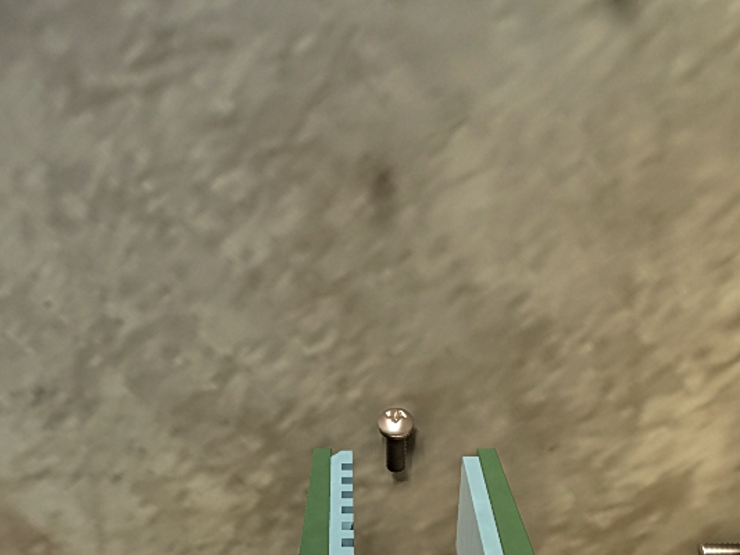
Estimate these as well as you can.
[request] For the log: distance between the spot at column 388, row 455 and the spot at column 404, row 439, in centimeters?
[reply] 0.6 cm
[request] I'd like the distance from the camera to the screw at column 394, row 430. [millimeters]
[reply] 178 mm
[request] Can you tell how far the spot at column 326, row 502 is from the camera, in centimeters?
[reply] 13.9 cm
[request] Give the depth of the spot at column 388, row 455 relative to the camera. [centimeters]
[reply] 18.5 cm
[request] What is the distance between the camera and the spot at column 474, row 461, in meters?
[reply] 0.152 m
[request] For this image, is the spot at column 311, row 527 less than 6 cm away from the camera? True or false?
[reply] false
